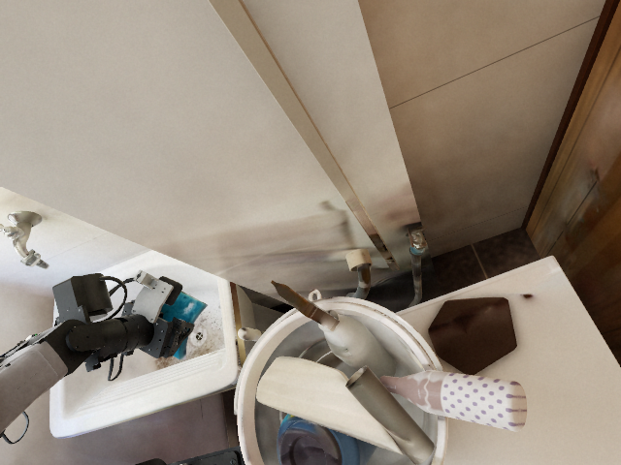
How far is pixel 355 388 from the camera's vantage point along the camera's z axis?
0.523 metres

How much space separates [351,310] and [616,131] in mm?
623

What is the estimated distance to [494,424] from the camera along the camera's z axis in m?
0.435

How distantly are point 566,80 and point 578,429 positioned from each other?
645 mm

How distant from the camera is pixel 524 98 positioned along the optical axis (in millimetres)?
807

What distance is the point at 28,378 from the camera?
17.80 inches

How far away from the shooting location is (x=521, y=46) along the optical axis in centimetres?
67.1

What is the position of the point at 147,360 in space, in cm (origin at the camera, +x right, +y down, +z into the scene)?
(-49.0, 38.5, 118.0)

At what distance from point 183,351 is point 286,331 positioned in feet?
0.790

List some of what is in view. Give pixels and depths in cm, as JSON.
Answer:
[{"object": "grey tube", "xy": [413, 440], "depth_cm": 51.0}, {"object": "dark brown slab", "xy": [465, 338], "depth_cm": 71.5}, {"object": "cream flat slab", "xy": [337, 404], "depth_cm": 54.6}, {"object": "spotted bottle", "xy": [438, 390], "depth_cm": 47.8}, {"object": "beige pipe socket", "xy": [356, 261], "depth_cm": 80.1}, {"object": "wall tap", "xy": [21, 230], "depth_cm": 74.1}]

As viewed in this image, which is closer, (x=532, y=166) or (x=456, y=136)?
(x=456, y=136)

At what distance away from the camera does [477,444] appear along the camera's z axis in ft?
2.213

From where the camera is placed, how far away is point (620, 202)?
82.4cm

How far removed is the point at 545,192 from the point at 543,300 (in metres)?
0.628

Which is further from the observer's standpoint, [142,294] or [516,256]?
[516,256]

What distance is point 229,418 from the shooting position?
66.16 inches

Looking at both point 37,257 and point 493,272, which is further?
point 493,272

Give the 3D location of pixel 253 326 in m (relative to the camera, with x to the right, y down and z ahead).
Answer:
(-0.154, 0.257, 1.070)
